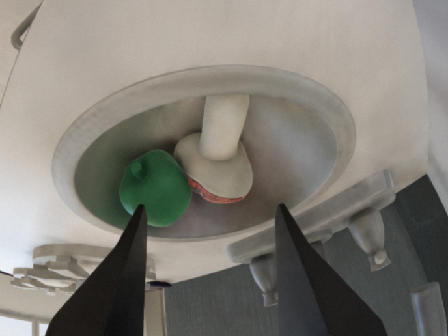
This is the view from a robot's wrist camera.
Operator: How far in front of the end effector tip, along its axis, is the tap handle seen at (371, 239) in cm? Just the number.
Robot: 0.7
Operator: Estimate the left/right move needed to align the gripper with the tap handle seen at (371, 239). In cm, please.
Robot: right 11.8
Operator: Is point (365, 129) sitting left or right of the fingertips?
Robot: right
Operator: Sideways adjustment for point (65, 237) in cm?
Robot: left 11.0
Operator: how much distance between gripper fingers and point (6, 260)
In cm, please. Just the number.
Robot: 30.3
Operator: Along the approach vector, what's the offset from the TCP to point (365, 129) in cm? Just the number.
Robot: 0.7
